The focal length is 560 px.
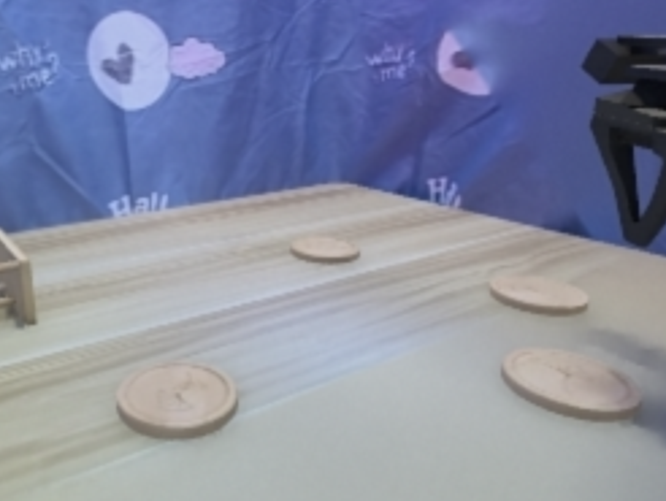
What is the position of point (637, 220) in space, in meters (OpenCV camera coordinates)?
(0.168, -0.019, 0.393)

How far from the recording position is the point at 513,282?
60.1 centimetres

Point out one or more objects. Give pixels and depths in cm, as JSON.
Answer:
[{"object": "round coaster", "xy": [561, 299], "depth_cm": 57.0}]

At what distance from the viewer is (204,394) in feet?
1.169

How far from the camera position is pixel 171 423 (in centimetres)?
32.1

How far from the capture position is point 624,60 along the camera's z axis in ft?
1.432

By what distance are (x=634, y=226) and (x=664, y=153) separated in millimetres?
55

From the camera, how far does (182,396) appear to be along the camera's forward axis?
350mm

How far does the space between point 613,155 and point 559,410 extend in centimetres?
15.8

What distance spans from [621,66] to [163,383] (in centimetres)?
37.6

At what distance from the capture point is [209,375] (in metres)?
0.379

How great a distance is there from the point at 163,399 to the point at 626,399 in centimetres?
28.9

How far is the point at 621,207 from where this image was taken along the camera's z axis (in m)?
0.397

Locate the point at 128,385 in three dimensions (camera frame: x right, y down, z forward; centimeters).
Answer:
(-13.9, 9.0, 35.3)

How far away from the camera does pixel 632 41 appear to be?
0.435 meters
